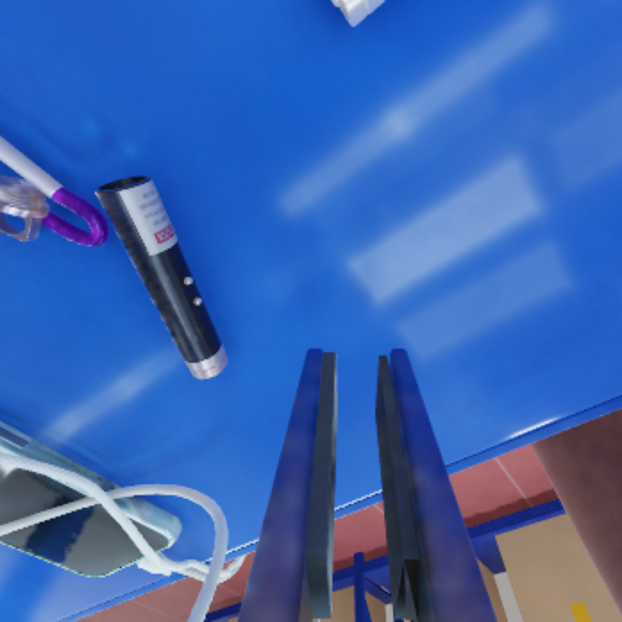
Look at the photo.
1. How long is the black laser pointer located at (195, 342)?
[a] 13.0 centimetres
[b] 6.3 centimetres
b
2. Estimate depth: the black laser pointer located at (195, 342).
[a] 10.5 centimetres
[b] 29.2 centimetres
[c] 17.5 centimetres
a
